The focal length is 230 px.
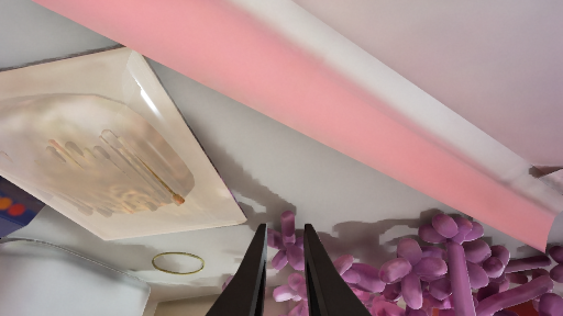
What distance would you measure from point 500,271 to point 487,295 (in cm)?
2.1

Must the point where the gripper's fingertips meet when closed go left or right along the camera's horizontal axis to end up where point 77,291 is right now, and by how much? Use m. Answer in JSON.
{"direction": "left", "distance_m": 0.136}

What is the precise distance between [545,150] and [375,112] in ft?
0.200

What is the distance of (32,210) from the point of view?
0.323 ft

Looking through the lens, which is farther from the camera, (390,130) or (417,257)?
(417,257)

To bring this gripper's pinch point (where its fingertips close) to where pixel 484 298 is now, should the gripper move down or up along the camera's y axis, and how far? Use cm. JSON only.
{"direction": "down", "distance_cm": 4.6}

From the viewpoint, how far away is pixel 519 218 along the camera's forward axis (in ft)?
0.314

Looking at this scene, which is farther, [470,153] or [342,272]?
[342,272]

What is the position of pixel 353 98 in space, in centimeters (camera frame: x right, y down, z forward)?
(2.0, -1.6, 6.2)

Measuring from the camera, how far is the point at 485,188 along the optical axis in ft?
0.281

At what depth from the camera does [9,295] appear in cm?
12.4

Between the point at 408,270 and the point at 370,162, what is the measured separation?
82 millimetres

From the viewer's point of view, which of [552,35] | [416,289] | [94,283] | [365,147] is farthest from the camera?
[94,283]

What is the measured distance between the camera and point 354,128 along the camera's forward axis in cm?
6.3

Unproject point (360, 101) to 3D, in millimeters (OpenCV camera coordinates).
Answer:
(22, -16, 63)

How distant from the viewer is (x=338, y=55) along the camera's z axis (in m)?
0.057

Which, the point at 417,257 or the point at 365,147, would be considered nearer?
the point at 365,147

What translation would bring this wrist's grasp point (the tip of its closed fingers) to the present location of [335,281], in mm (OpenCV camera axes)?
(16, 4, -40)

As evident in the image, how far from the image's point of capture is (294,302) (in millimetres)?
204

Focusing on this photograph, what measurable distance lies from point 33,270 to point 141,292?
7.7cm

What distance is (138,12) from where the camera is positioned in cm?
4.4

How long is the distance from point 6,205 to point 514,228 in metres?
0.207

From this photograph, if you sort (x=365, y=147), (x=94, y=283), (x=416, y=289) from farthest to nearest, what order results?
1. (x=94, y=283)
2. (x=416, y=289)
3. (x=365, y=147)

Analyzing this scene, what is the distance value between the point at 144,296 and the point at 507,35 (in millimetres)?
259

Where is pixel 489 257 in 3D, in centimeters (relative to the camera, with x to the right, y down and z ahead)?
(11.8, 5.6, 12.9)

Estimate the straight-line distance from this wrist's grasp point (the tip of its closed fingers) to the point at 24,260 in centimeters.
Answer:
15.7

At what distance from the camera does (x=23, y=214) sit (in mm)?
96
